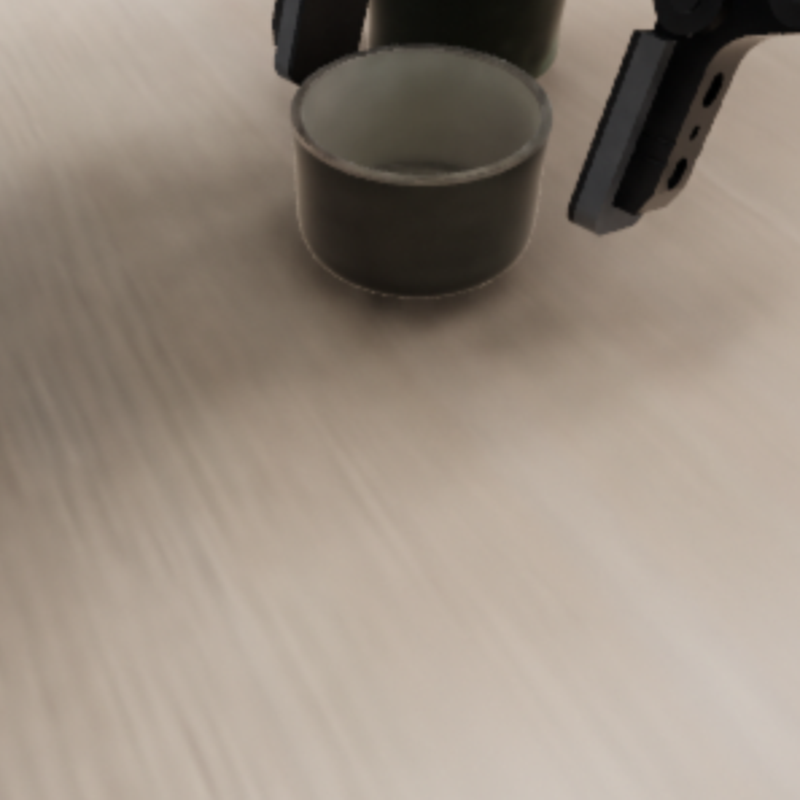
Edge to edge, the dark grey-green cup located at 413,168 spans 5 cm.
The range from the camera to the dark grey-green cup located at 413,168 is 24 cm.
